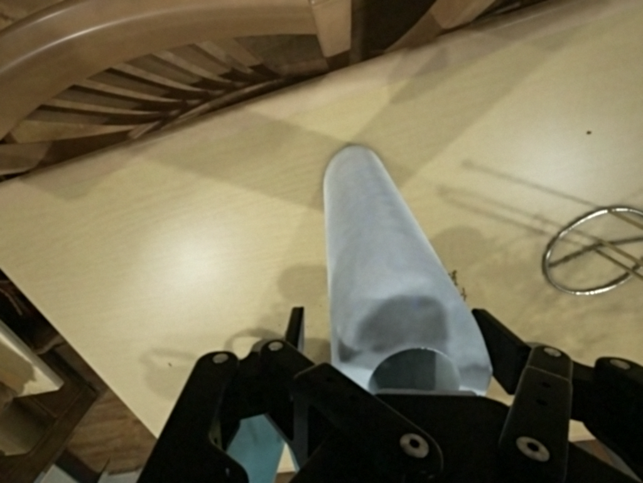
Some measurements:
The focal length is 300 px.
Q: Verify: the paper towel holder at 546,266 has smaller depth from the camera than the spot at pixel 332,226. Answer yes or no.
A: no
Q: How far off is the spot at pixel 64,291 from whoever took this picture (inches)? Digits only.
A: 18.6
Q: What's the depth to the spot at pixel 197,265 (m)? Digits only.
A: 0.438
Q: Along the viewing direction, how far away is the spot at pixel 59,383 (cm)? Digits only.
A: 114.9
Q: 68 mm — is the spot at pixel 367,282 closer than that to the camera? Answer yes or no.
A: no
